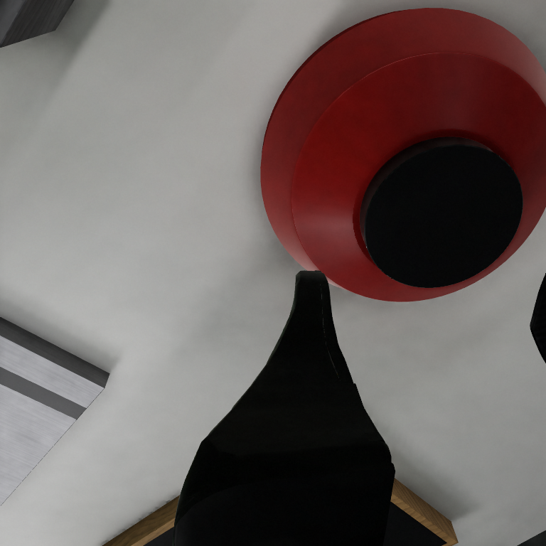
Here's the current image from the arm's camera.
> Less than 30 cm from the camera: is that where the red bowl @ <411, 193> is?
[A] Yes [B] No
[A]
> What's the distance from my viewpoint to the surface at <274, 328>?
[A] 13 cm [B] 7 cm [C] 23 cm
[C]
> Which object, the surface at <112, 325> or the surface at <264, 6>, has more distance to the camera?
[A] the surface at <264, 6> [B] the surface at <112, 325>
[B]
